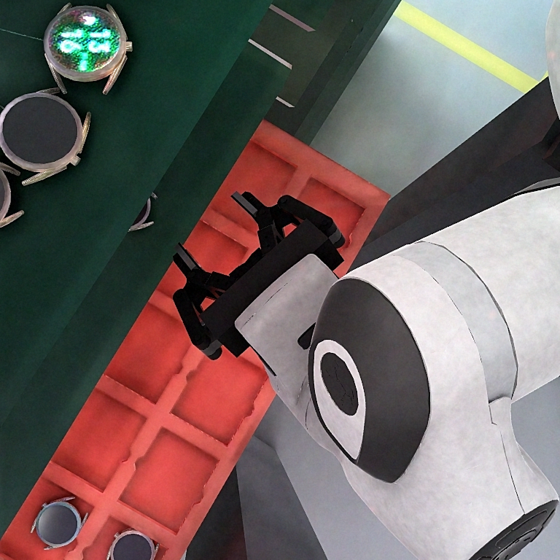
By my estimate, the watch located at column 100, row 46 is 42.8 cm from the camera.
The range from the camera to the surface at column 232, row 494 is 110.7 cm.
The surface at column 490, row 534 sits 36.3 cm from the camera.
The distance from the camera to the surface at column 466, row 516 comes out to 36.4 cm.
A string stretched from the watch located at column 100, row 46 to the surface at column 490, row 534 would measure 33.1 cm.
